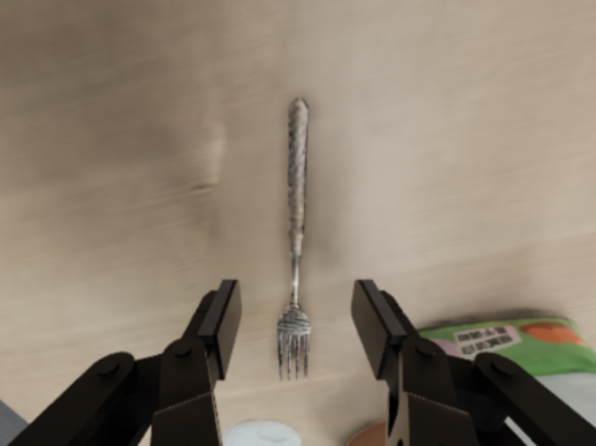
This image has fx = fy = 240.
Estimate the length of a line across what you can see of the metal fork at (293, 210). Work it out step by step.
True size ≈ 13.7 cm
Edges: (293, 100), (293, 334)
Size in pixels = 334 − 100 = 234 px
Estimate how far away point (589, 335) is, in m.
0.173
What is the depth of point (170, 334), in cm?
17.1
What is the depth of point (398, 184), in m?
0.126
